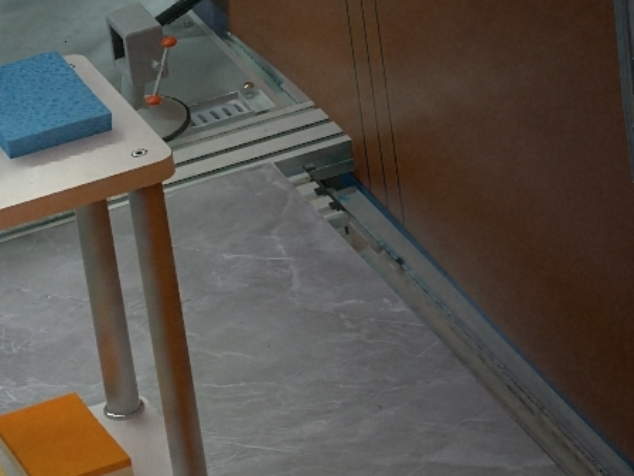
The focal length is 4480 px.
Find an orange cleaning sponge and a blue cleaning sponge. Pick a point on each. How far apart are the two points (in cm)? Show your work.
Orange cleaning sponge: pixel (77, 445), depth ≈ 323.9 cm
Blue cleaning sponge: pixel (33, 104), depth ≈ 310.2 cm
Offset in the image plane ≈ 23.9 cm
Depth offset = 323.9 - 310.2 = 13.7 cm
Straight-line distance = √(offset in the image plane² + depth offset²) = √(23.9² + 13.7²) = 27.5 cm
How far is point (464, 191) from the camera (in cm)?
350.8
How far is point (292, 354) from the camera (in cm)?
347.3
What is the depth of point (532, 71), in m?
3.26
